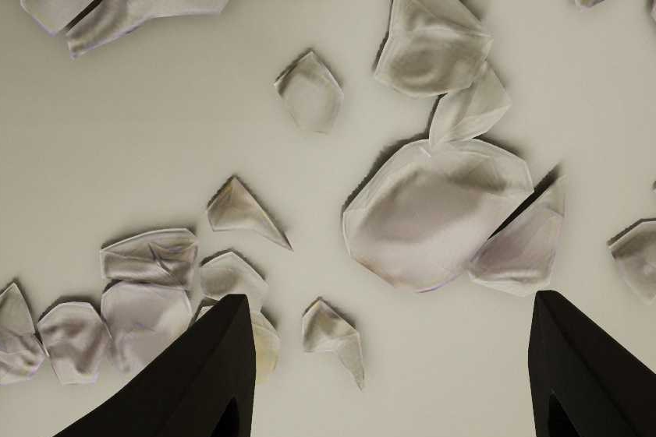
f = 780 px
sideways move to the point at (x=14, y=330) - left by 121 mm
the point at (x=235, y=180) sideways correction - left by 44 mm
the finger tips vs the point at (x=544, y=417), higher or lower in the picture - higher
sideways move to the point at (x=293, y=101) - left by 25 mm
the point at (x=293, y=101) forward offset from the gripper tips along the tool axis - 105 mm
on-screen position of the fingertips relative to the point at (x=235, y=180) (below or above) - below
